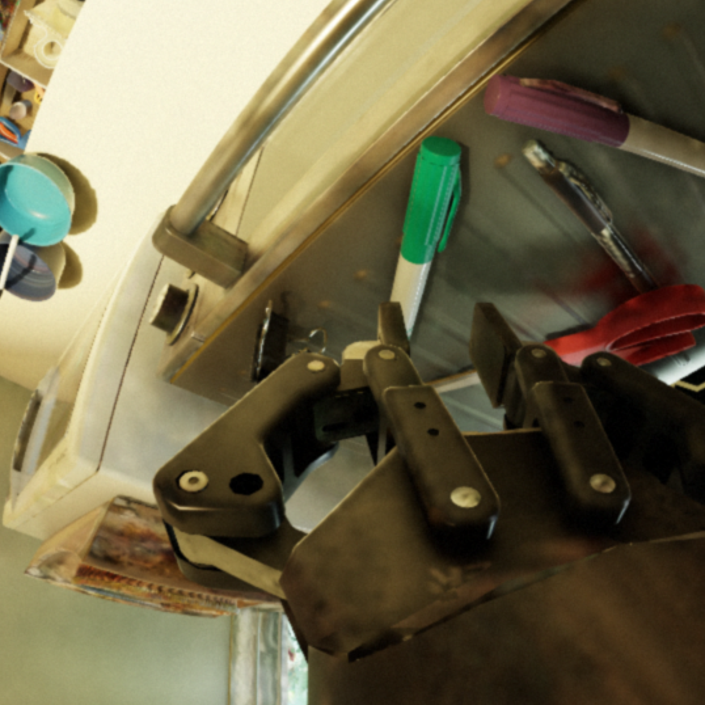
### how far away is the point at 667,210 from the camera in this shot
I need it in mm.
About 184 millimeters.

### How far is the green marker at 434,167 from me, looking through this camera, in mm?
About 158 millimeters.

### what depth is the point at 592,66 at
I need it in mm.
About 132 millimeters.

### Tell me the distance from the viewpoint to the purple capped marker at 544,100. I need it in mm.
About 134 millimeters.

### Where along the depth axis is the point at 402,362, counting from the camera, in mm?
About 121 millimeters.

